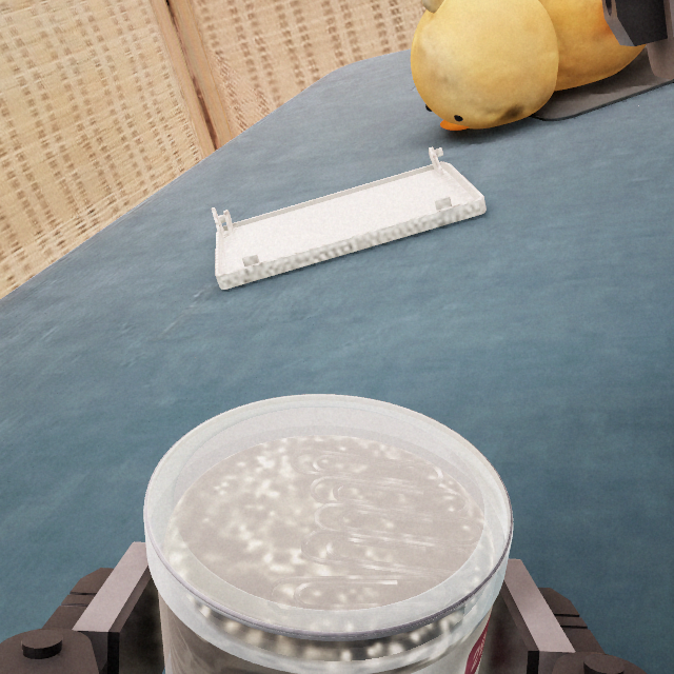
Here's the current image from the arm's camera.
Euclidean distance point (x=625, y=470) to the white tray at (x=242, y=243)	11.5 inches.
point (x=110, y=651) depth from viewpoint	4.4 inches.
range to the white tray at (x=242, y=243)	18.2 inches.
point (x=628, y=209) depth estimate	14.5 inches.
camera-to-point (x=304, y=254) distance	16.0 inches.
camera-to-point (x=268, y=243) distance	17.7 inches.
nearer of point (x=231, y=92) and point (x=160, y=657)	Point (x=160, y=657).
